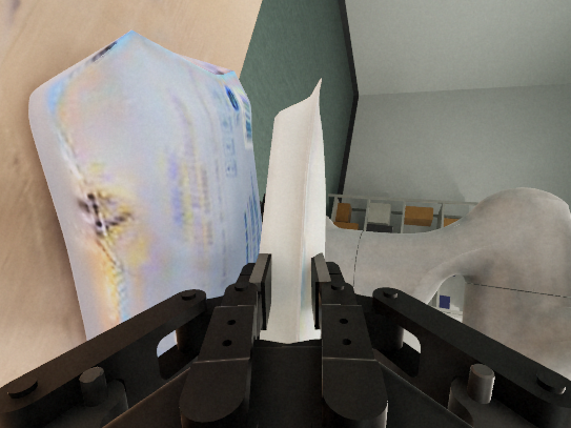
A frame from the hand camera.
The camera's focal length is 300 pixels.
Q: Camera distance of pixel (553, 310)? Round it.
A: It's about 30cm away.
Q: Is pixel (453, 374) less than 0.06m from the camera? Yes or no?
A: no
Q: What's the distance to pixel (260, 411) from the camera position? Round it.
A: It's 6cm away.
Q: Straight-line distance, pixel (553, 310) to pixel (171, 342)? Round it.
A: Somewhere around 37cm.
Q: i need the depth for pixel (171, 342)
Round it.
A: Looks like 18cm.
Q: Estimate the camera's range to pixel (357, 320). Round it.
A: About 8cm.
